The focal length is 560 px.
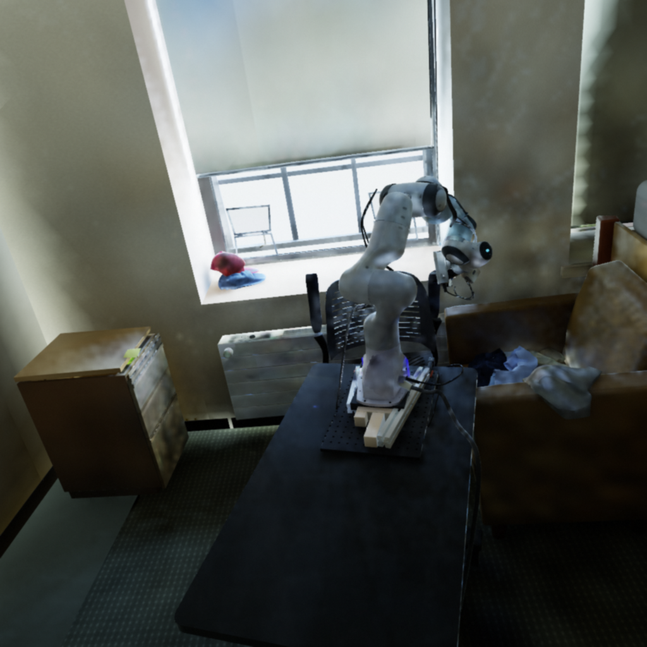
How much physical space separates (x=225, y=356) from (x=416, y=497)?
1.49m

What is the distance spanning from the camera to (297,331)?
2757 mm

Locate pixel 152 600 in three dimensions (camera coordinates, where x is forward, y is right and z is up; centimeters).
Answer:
(215.6, -66.2, -107.3)

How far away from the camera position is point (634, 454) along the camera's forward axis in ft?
6.36

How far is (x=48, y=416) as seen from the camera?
8.256 feet

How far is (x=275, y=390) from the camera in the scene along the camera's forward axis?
2842 millimetres

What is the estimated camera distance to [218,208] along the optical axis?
3.09 meters

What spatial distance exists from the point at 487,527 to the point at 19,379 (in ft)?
6.84

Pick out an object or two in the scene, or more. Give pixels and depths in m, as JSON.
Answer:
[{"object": "red cap", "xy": [227, 260], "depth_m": 2.891}, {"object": "blue cap", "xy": [222, 283], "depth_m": 2.902}, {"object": "light grey cloth", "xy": [546, 379], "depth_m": 1.858}]

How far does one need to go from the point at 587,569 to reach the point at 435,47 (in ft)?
7.44

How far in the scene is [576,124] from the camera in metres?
2.33

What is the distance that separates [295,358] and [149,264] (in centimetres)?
84.2

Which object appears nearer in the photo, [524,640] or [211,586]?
[211,586]

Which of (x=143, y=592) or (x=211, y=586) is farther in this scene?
(x=143, y=592)

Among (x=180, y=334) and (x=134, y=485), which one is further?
(x=180, y=334)

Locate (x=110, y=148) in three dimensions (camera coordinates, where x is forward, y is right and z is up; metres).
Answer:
(2.462, -0.944, 0.773)

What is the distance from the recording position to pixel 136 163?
8.144 ft

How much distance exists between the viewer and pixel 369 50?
2580 mm
